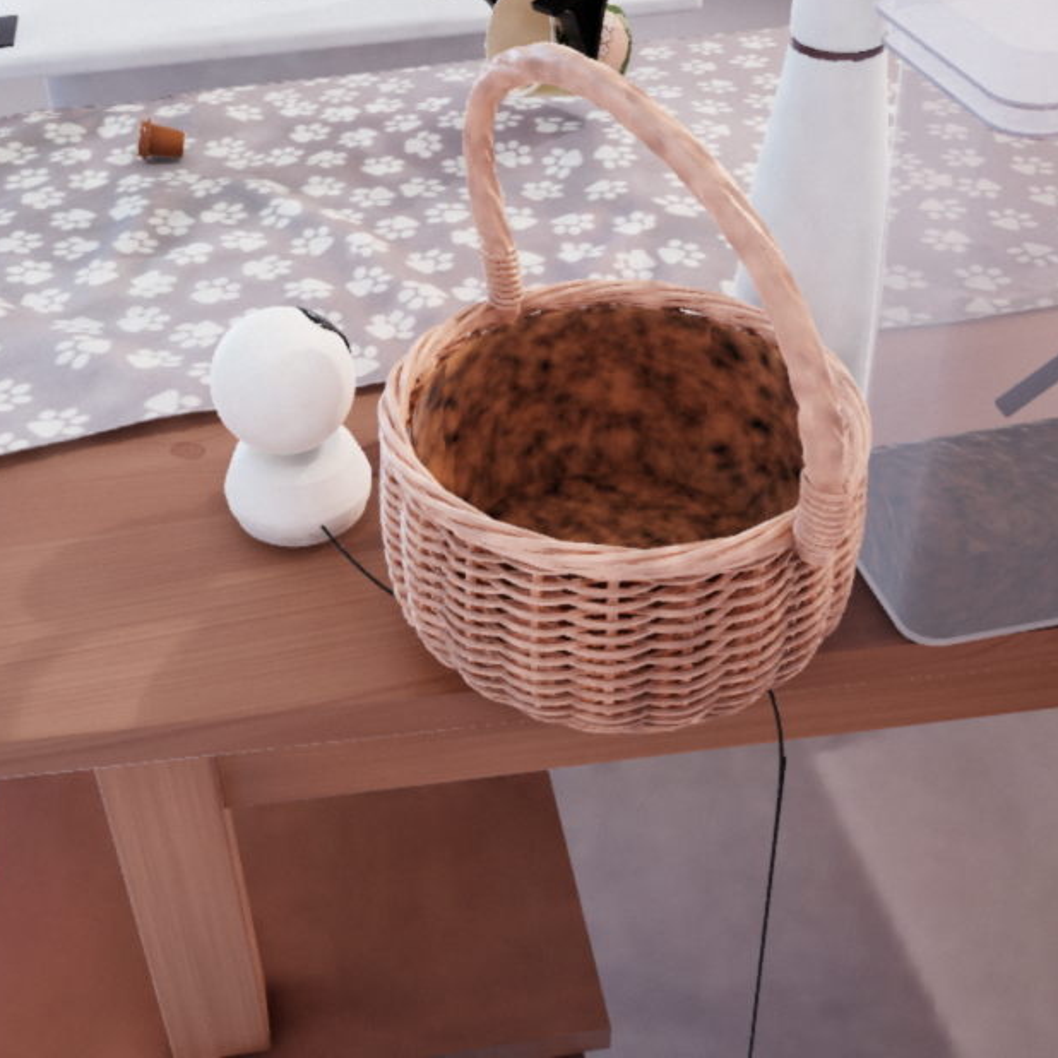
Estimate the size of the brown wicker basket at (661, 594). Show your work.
Real span ≈ 23.1 cm
Edges: (548, 722), (714, 157)
Span in the image = √((714 - 548)² + (722 - 157)²) = 589 px
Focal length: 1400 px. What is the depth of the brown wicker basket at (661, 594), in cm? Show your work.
Distance from the camera = focal length × real span / span in the image = 1400 × 23.1 / 589 = 54.9 cm
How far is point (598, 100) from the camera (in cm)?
52.1
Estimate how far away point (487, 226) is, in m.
0.624
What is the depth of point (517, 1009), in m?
0.782
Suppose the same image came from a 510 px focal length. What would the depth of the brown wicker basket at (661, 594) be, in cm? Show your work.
Distance from the camera = focal length × real span / span in the image = 510 × 23.1 / 589 = 20.0 cm
